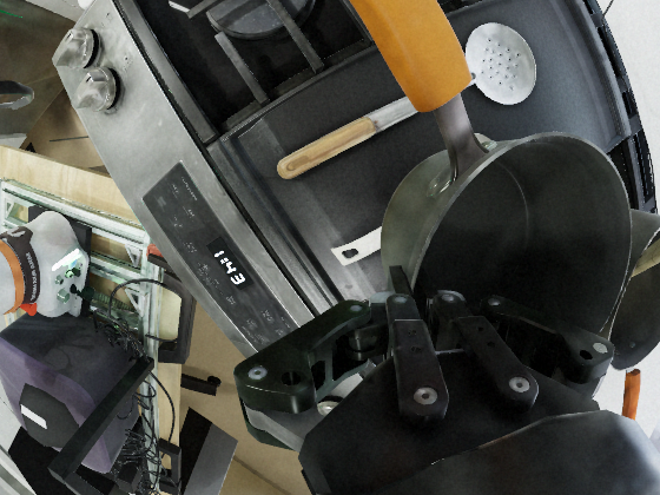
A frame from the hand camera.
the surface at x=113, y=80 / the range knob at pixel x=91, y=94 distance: 0.03 meters
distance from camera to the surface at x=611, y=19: 0.26 meters
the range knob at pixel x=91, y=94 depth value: 0.25 meters
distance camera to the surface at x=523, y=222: 0.25 meters
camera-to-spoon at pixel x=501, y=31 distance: 0.25 meters
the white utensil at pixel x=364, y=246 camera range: 0.30 meters
